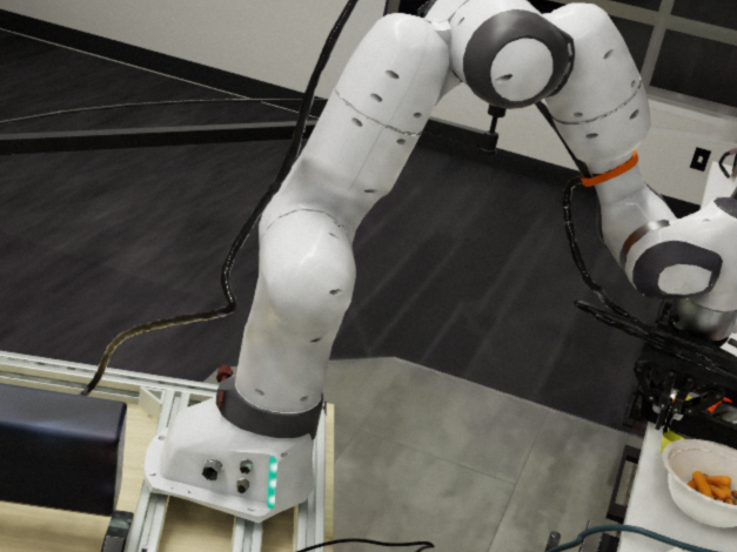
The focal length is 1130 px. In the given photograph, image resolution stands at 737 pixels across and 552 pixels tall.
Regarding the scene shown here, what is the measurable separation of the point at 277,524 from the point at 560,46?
0.720 meters

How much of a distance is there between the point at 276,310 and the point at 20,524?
1.469 feet

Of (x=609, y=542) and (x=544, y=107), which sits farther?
(x=609, y=542)

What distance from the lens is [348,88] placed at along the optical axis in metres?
1.227

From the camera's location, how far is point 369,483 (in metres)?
2.887

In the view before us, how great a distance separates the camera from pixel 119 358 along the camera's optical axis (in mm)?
3222

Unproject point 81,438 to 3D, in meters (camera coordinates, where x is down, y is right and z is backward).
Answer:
(0.181, -0.319, -1.245)

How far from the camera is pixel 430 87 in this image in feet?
4.014

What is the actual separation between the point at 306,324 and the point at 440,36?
13.63 inches

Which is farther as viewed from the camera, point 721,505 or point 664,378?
point 664,378

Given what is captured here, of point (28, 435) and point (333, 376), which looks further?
point (333, 376)

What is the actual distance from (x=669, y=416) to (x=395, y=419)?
1.644 meters

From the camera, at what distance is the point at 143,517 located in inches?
54.61

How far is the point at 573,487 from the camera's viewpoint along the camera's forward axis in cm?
303.6

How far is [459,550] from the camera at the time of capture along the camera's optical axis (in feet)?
8.867

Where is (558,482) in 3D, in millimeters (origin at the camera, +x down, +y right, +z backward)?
(560, 516, -3049)

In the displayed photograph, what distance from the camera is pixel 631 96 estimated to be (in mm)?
1281
